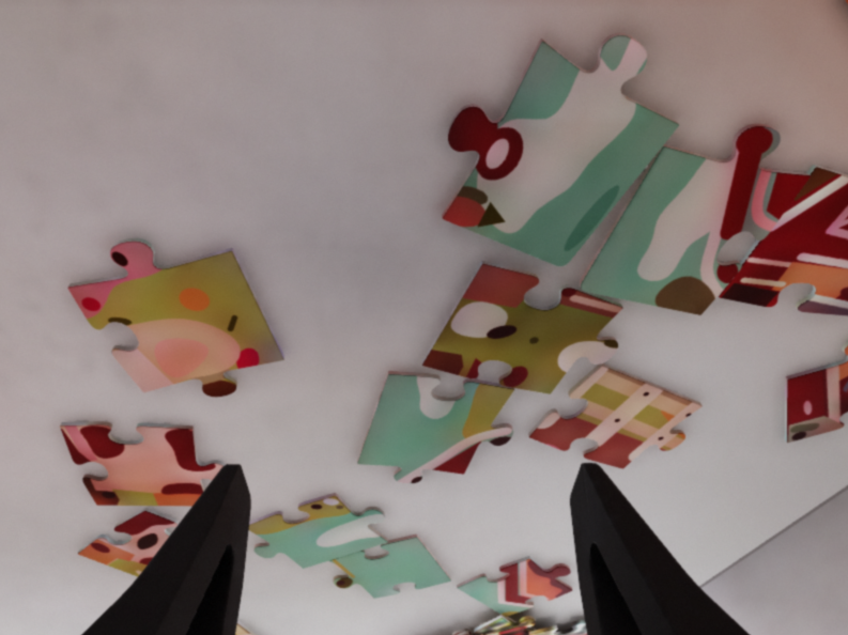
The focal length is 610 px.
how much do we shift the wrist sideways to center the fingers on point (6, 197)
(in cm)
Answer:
left: 10.8
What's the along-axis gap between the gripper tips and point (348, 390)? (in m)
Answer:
0.077
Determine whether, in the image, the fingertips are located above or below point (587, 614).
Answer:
above
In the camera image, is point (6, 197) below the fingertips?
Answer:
no
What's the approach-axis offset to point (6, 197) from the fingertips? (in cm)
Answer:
7.3
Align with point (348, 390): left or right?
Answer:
left
